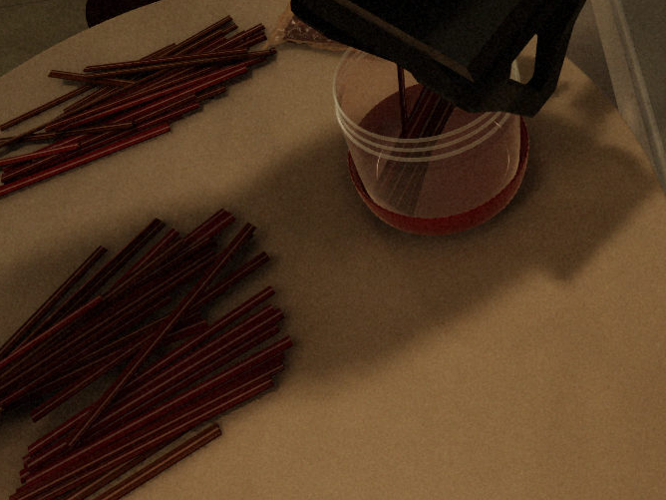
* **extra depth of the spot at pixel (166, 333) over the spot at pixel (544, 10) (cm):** 15.1
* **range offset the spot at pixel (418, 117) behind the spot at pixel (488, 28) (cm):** 15.8
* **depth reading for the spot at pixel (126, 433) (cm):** 27.2
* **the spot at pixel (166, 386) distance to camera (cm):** 27.9
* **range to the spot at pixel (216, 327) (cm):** 28.9
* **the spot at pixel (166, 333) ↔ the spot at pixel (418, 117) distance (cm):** 15.6
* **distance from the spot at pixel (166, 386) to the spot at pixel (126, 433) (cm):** 2.5
